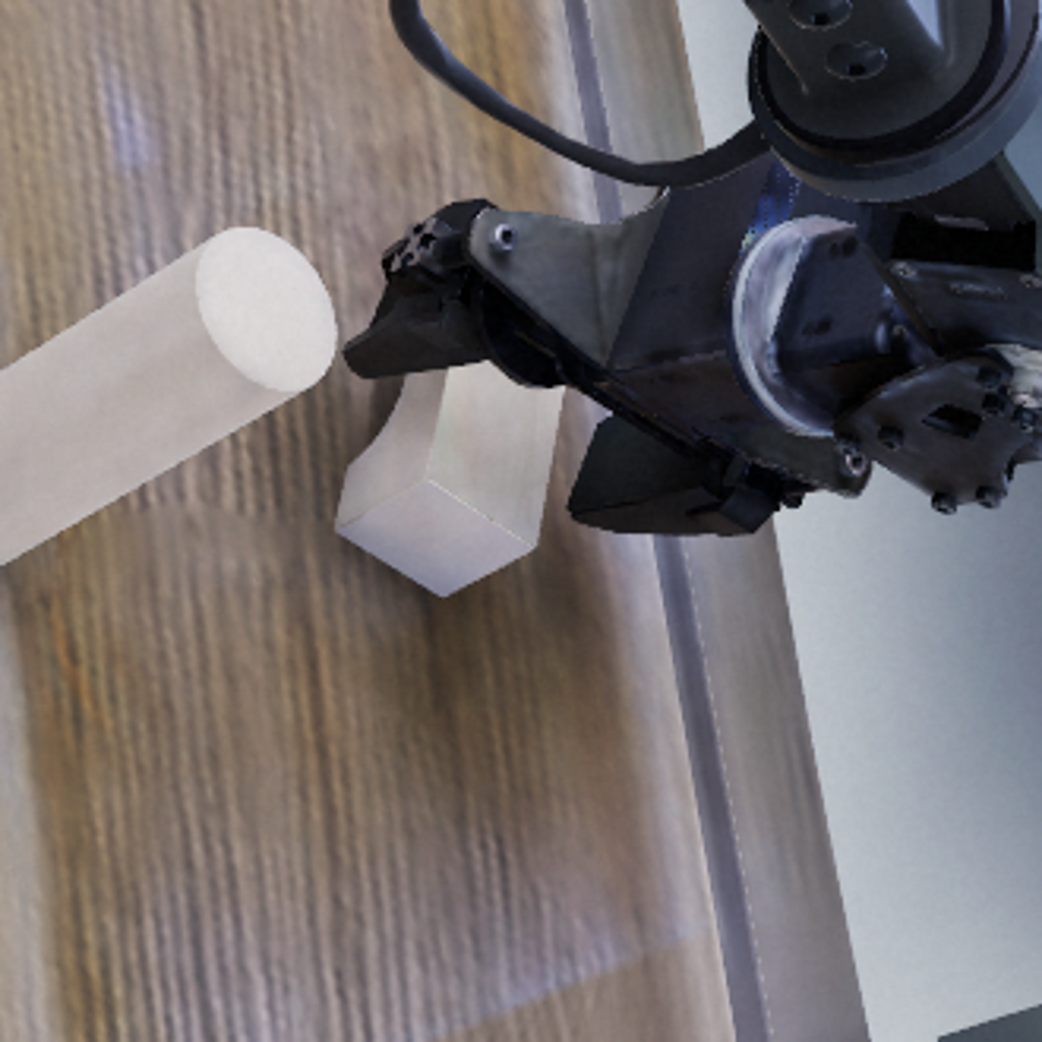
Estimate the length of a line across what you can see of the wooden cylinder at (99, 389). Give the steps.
True size ≈ 2.9 cm
Endpoints: (63, 331), (154, 476)
Size in pixels = √((154 - 63)² + (476 - 331)²) = 171 px
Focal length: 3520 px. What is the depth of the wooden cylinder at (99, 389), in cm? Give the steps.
Depth = focal length × true size / size in pixels = 3520 × 2.9 / 171 = 59.7 cm
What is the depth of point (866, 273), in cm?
61.4
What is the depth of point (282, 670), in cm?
67.6
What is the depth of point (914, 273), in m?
0.562
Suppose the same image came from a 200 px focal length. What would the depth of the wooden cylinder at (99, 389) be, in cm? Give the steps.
Depth = focal length × true size / size in pixels = 200 × 2.9 / 171 = 3.4 cm
